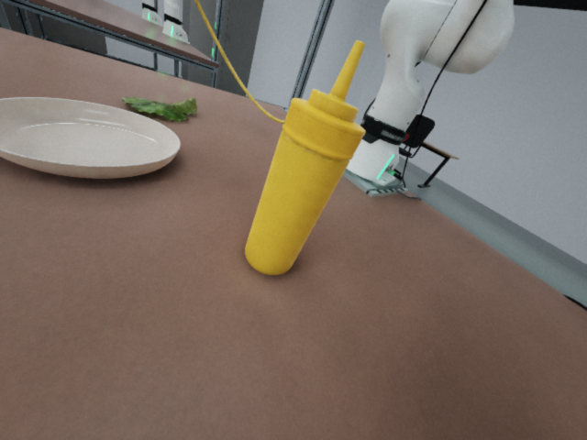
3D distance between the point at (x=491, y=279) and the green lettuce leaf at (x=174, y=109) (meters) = 0.786
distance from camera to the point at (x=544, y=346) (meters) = 0.302
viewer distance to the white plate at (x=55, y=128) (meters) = 0.279
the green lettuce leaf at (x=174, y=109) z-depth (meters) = 0.470
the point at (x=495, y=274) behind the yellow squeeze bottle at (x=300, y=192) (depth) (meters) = 0.276
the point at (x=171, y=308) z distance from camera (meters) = 0.164
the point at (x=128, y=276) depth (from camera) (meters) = 0.171
